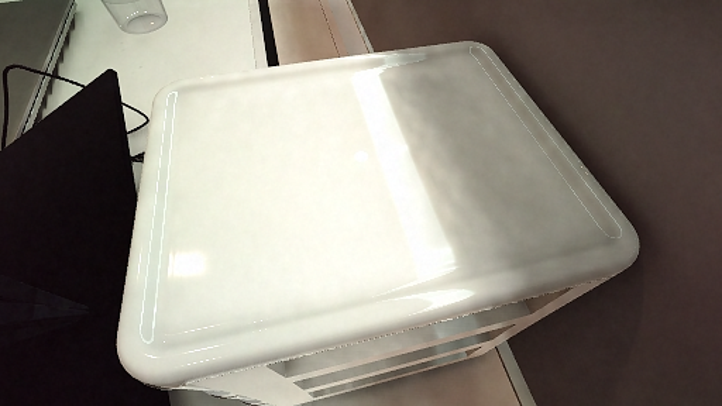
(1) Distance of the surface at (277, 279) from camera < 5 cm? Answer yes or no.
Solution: no
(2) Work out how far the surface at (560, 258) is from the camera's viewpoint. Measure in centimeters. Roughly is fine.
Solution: around 11 cm
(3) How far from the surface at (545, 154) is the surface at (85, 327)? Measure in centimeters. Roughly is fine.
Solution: around 24 cm
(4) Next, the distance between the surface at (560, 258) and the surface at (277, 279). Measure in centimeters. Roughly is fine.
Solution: around 9 cm
